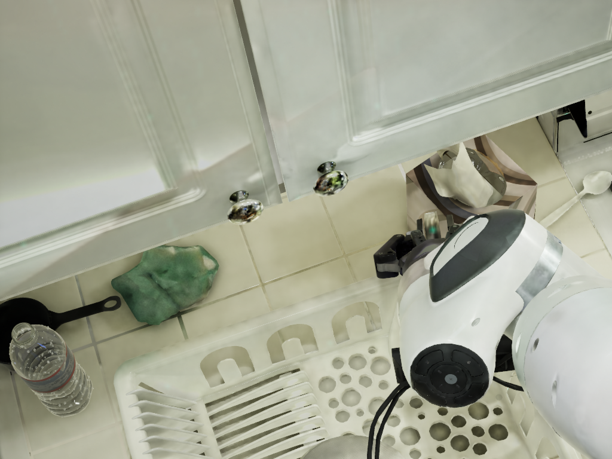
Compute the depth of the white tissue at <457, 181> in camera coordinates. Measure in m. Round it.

About 1.4 m

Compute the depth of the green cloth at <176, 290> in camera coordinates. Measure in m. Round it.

About 1.5 m

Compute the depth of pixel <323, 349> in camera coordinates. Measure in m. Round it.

About 1.5 m

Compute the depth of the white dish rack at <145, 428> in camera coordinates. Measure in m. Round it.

About 1.4 m

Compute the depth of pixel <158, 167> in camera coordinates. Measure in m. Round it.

About 1.0 m

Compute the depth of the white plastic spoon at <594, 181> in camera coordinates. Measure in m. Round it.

About 1.6 m

